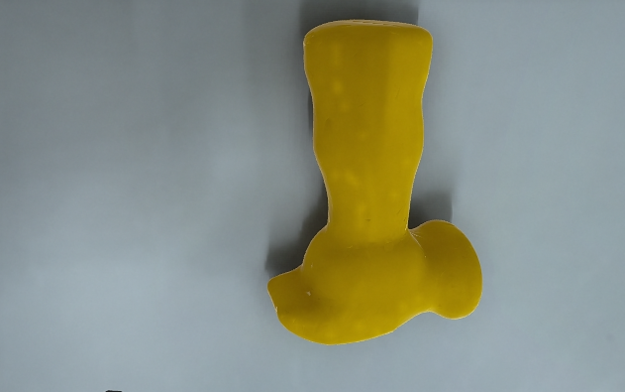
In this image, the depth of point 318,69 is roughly 17.0 cm.
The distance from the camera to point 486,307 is 27.0 cm.
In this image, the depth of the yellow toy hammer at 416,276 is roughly 19.8 cm.
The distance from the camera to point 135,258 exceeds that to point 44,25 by 4.2 cm.
